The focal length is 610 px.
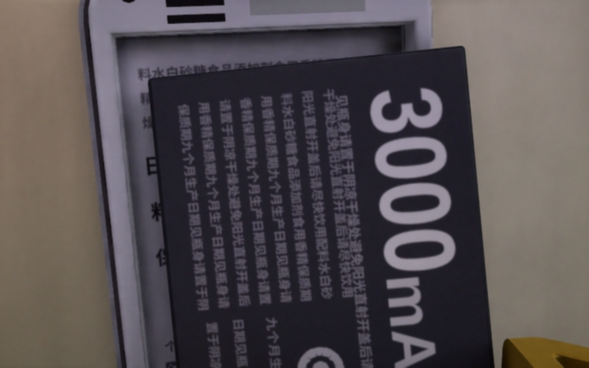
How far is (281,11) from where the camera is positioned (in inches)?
3.82

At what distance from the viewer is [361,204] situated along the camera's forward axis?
0.295ft

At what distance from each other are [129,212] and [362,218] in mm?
38

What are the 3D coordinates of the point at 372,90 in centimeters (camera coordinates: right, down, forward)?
(1.1, -1.4, 8.9)

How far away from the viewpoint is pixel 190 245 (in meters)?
0.091

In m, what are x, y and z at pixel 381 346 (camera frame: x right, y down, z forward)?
(0.013, 0.024, 0.090)

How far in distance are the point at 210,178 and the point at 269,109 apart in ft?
0.044

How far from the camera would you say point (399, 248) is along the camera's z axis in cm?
9.0

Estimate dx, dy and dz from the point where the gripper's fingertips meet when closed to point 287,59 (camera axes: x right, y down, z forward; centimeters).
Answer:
(-0.7, -5.1, 1.2)

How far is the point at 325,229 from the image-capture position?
9.0cm

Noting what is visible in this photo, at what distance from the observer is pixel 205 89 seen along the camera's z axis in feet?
0.296

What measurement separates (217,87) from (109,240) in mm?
33

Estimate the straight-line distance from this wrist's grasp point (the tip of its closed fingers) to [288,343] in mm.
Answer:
9

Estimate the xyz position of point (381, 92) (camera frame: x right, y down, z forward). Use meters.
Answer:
(0.013, -0.014, 0.089)

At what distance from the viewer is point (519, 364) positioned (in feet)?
0.274

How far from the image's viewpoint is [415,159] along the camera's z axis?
0.293 feet

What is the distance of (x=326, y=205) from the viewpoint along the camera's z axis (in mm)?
90

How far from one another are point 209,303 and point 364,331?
0.077 ft

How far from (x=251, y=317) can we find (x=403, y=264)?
2.4cm

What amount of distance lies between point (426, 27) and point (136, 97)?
0.050 m

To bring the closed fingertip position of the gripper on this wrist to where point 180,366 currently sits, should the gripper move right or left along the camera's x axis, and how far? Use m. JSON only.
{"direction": "left", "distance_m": 0.023}
